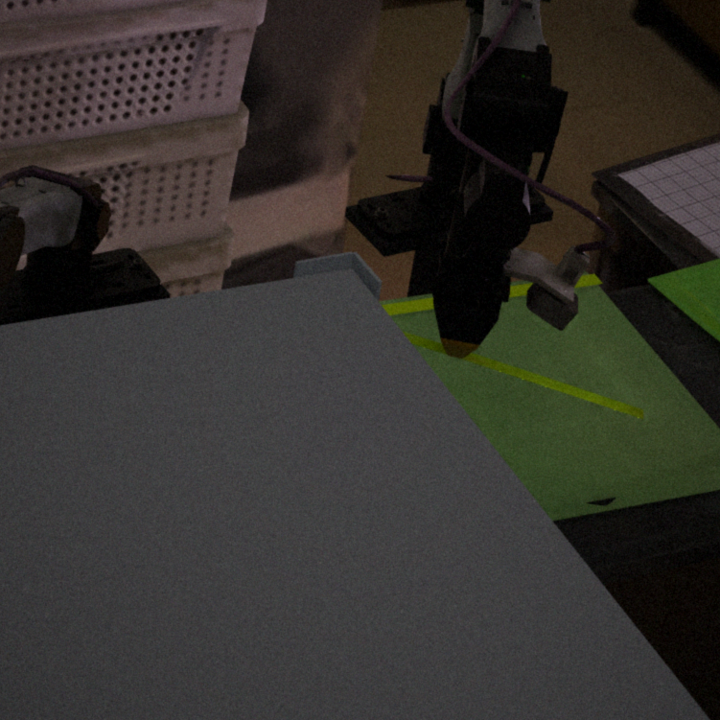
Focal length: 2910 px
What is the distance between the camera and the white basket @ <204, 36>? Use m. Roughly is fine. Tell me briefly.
The camera is 3.6 meters from the white basket @ <204, 36>.
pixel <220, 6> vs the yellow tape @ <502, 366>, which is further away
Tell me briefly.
Pixel <220, 6> lies farther out.
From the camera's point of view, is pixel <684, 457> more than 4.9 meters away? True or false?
False
